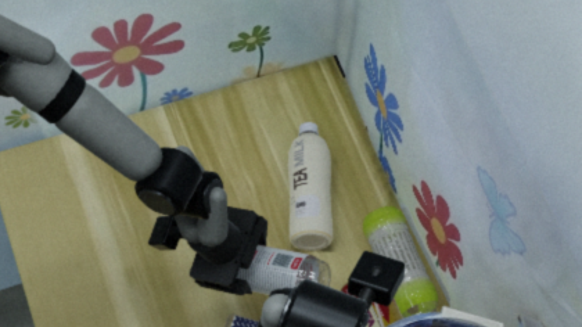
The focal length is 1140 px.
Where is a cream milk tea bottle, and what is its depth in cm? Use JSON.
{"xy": [308, 171], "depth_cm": 174.5}
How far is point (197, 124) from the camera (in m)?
1.860
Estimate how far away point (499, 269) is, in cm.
146.3
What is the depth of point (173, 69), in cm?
181.2
